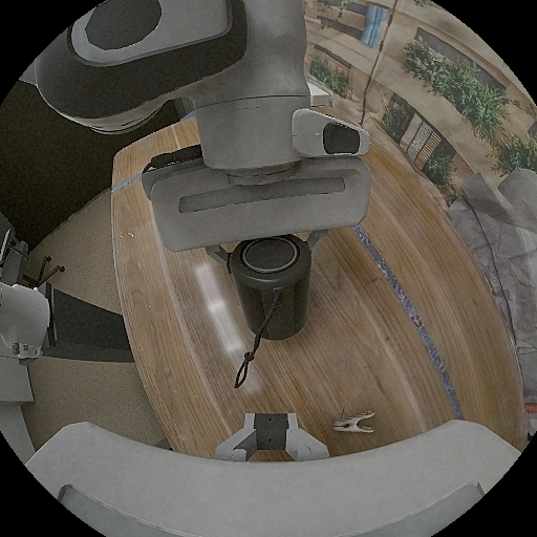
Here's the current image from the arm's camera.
Work out how the tool tip must move in its own frame to touch the gray clothespin at <347, 424>. Report lengths in centimetres. 11.6 cm to the right, 13.8 cm down, 13.8 cm forward
how far ahead along the gripper direction is the point at <143, 282>
Report lengths in centimetres. 24.4 cm
Across and up/down, how far is the point at <361, 263> from where the TCP is pointing? Report lengths in centimetres. 16.2 cm to the right, 10.1 cm up
Starting from the current fingertip position, how should the arm move in the gripper frame to reach the point at <215, 276>? Report lengths in centimetres. 9.1 cm to the left, 8.0 cm up, 24.6 cm forward
